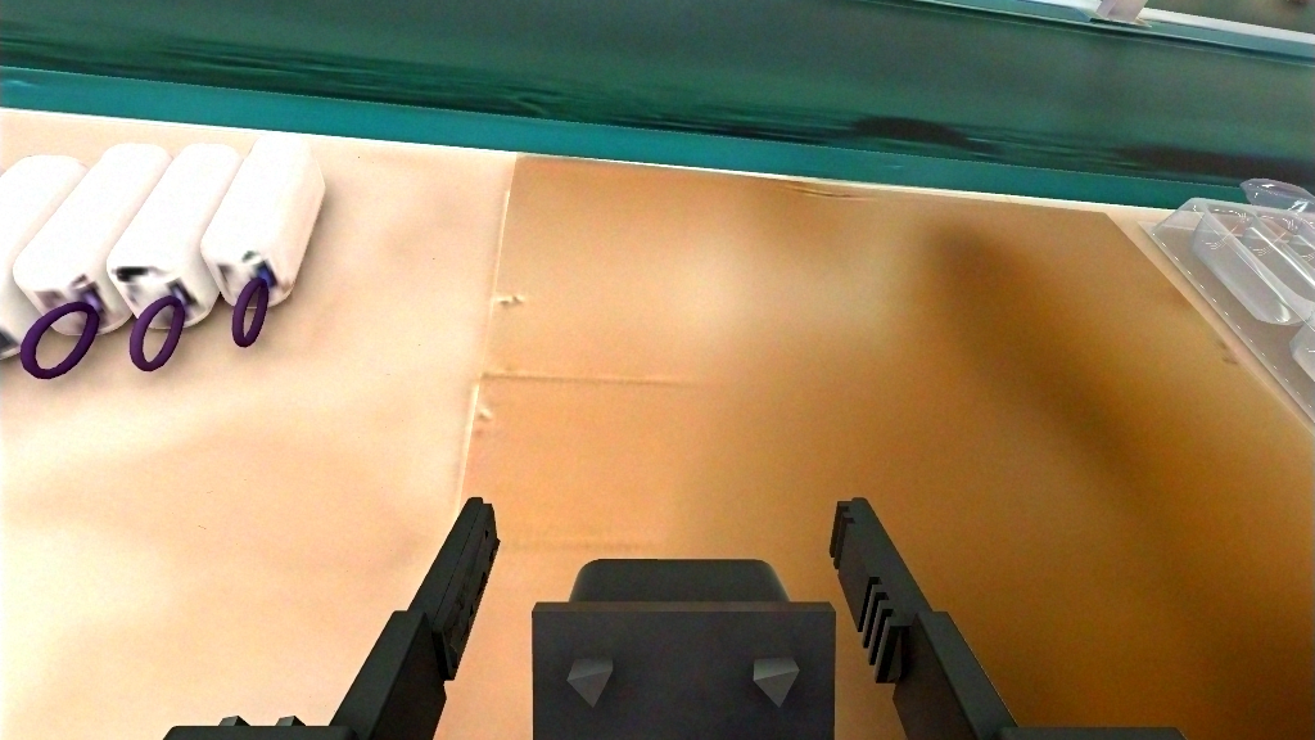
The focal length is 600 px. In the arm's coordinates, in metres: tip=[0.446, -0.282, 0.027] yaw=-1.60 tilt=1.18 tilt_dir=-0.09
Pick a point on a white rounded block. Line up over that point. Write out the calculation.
White rounded block: at (165, 239)
Going straight down, the gripper lands at: (626, 638)
Gap right in the picture ≈ -0.210 m
Gap up in the picture ≈ 0.146 m
Picture right, in the arm's axes = (cos(yaw), sin(yaw)) = (cos(-1.60), sin(-1.60)) = (-0.029, -1.000)
Picture up, in the arm's axes = (-sin(yaw), cos(yaw)) = (1.000, -0.029)
Move = gap right × picture right + gap up × picture up = -0.210 × (-0.029, -1.000) + 0.146 × (1.000, -0.029) = (0.152, 0.206) m
New position = tip + move = (0.446, -0.282) + (0.152, 0.206) = (0.598, -0.076) m
Distance to move = √(0.152² + 0.206²) = 0.256 m
Already lined up (within 0.02 m)? 0.256 ≥ 0.02, so no
